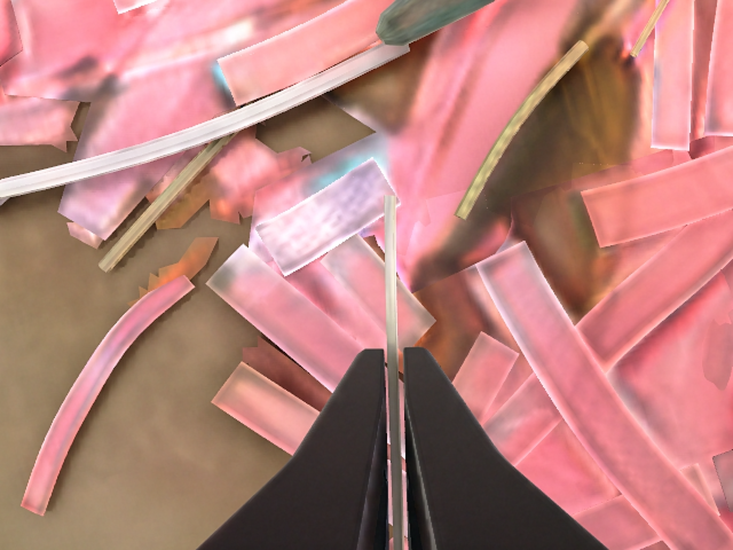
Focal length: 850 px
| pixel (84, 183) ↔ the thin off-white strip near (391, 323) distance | 12.4 cm |
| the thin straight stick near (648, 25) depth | 19.8 cm |
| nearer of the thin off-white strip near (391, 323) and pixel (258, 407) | The thin off-white strip near (391, 323) |
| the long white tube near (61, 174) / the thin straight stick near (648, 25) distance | 14.1 cm |
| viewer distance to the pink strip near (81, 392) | 20.5 cm |
